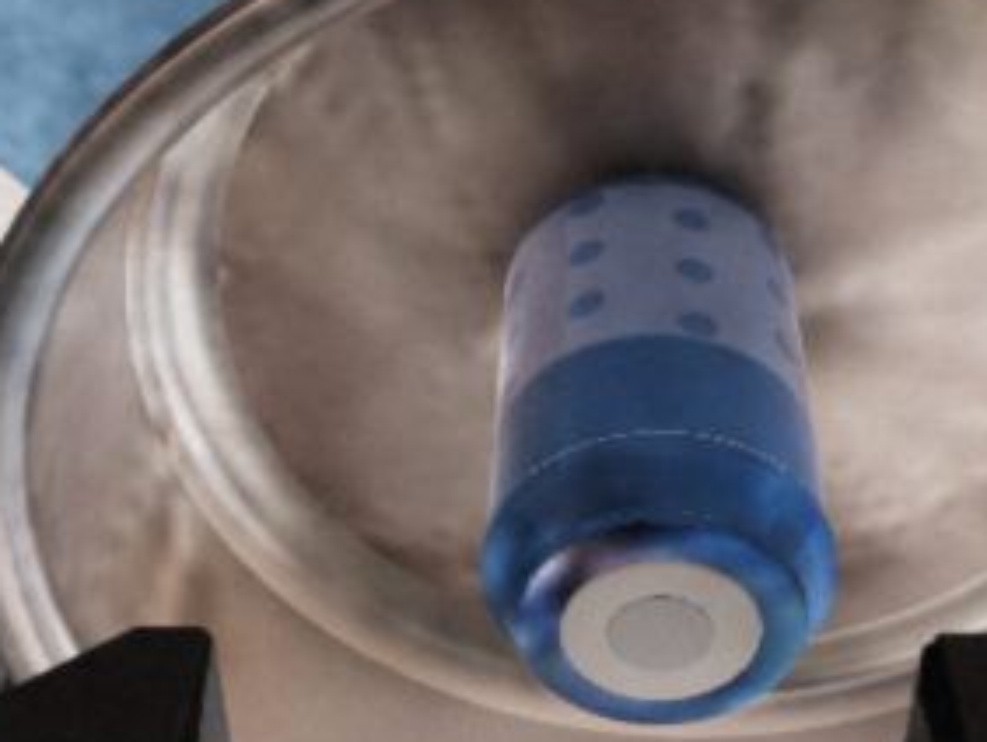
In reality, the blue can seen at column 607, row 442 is 2 cm wide.
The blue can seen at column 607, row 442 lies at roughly 10 cm from the camera.
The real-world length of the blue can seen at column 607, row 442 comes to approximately 4 cm.
